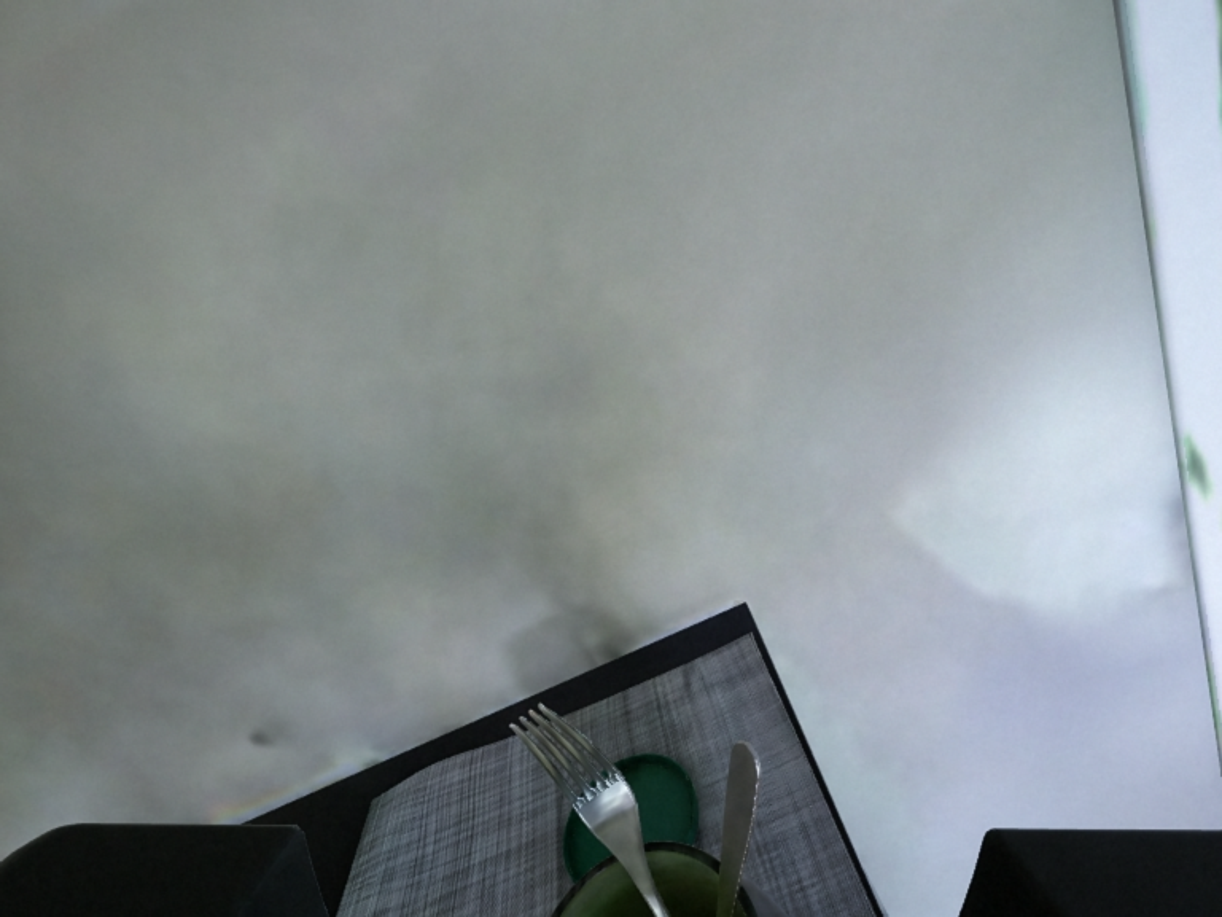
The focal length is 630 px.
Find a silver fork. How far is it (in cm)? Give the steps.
Pixel: (614, 798)
Opposite edges: (585, 824), (631, 789)
Size in the image = √((631 - 585)² + (824 - 789)²) = 58 px
Physical size ≈ 2.3 cm
Distance = focal length · physical size / size in the image = 630 · 2.3 / 58 = 25.0 cm
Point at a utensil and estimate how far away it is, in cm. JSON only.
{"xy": [743, 776], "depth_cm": 20.3}
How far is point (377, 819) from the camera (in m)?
0.478
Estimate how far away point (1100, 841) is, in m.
0.043
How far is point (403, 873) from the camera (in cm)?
42.4
